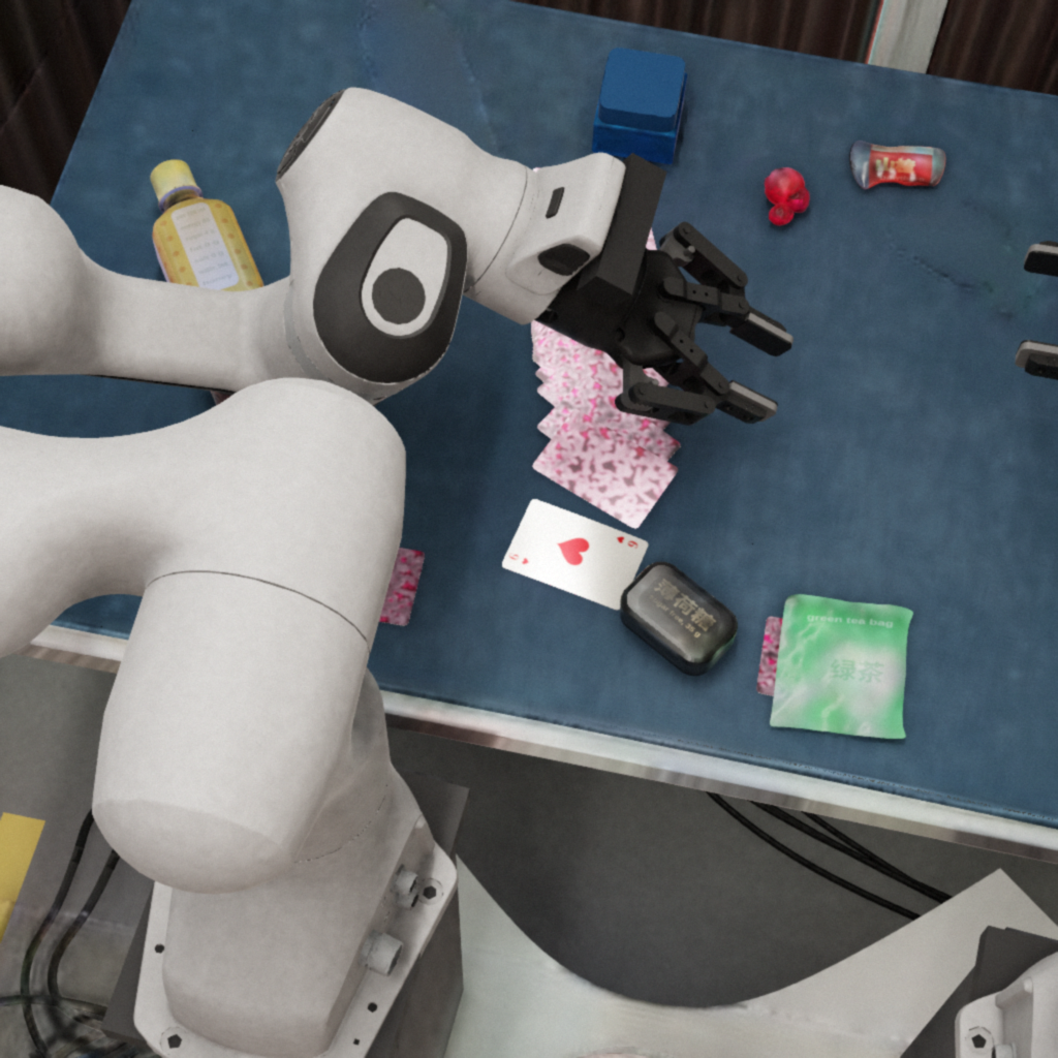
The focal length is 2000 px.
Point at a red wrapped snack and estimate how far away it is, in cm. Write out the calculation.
Pixel: (875, 162)
Endpoints: (850, 164), (945, 164)
Apparent span = 945 - 850 = 95 px
True span: about 7.2 cm
Distance from the camera = focal length * true span / apparent span = 2000 * 7.2 / 95 = 151.6 cm
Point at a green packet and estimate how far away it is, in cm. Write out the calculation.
Pixel: (863, 649)
Endpoints: (778, 659), (906, 673)
Apparent span = sqrt((906 - 778)^2 + (673 - 659)^2) = 129 px
True span: about 8.4 cm
Distance from the camera = focal length * true span / apparent span = 2000 * 8.4 / 129 = 130.2 cm
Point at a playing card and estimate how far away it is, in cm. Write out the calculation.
Pixel: (565, 558)
Endpoints: (516, 532), (634, 576)
Apparent span = sqrt((634 - 516)^2 + (576 - 532)^2) = 126 px
True span: about 8.6 cm
Distance from the camera = focal length * true span / apparent span = 2000 * 8.6 / 126 = 136.5 cm
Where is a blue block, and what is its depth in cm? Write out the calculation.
Pixel: (647, 124)
Endpoints: (599, 98), (681, 112)
Apparent span = sqrt((681 - 599)^2 + (112 - 98)^2) = 83 px
True span: about 6.5 cm
Distance from the camera = focal length * true span / apparent span = 2000 * 6.5 / 83 = 156.6 cm
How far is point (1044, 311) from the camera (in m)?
1.453
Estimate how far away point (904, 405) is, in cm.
141.6
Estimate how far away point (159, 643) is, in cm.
89.6
